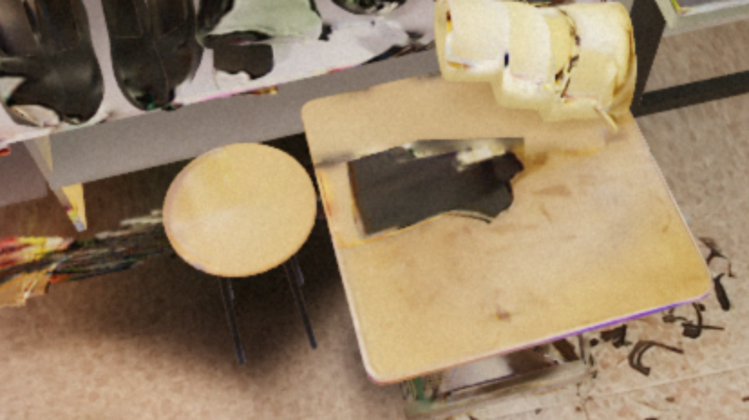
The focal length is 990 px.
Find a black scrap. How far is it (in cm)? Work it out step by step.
Pixel: (476, 187)
Edge pixels: (349, 196), (524, 168)
Size in pixels = √((524 − 349)² + (196 − 168)²) = 177 px
True size ≈ 32.0 cm
Distance from the camera = focal length × true size / size in pixels = 990 × 32.0 / 177 = 179.0 cm
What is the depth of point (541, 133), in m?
1.827
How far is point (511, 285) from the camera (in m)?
1.688
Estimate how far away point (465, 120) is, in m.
1.860
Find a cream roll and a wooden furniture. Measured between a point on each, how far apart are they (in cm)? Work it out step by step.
Cream roll: pixel (596, 60), depth ≈ 169.7 cm
Wooden furniture: pixel (415, 314), depth ≈ 168.2 cm
Offset across the image ≈ 53.6 cm
Depth offset = 169.7 − 168.2 = 1.5 cm
Distance = √(offset across the image² + depth offset²) = √(53.6² + 1.5²) = 53.6 cm
